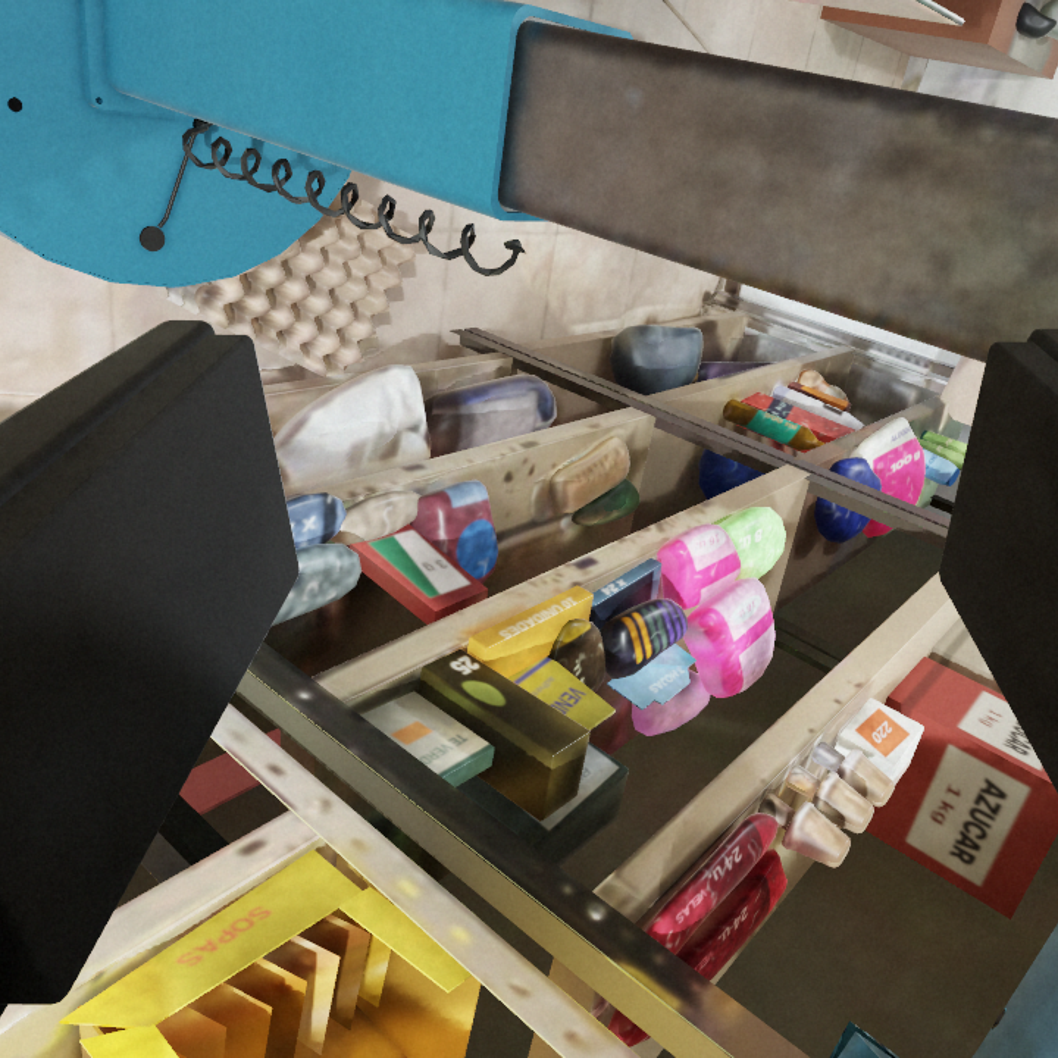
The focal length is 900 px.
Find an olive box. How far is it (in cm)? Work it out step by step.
Location: (517, 725)
Opposite edges: (420, 672), (578, 786)
Size in the image = sqrt((578 - 420)^2 + (786 - 672)^2) = 195 px
Actual size: about 17.9 cm
Distance from the camera = focal length * actual size / size in the image = 900 * 17.9 / 195 = 82.6 cm
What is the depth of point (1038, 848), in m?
1.005
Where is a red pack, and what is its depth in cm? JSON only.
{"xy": [686, 917], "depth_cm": 62.9}
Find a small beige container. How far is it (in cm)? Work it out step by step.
Location: (800, 835)
Opposite edges: (765, 795), (840, 863)
Size in the image = sqrt((840 - 765)^2 + (863 - 795)^2) = 101 px
Actual size: about 8.0 cm
Distance from the camera = focal length * actual size / size in the image = 900 * 8.0 / 101 = 71.3 cm
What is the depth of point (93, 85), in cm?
90.8
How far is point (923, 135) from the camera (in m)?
0.478
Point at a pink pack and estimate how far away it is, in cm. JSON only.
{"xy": [714, 638], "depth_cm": 110.9}
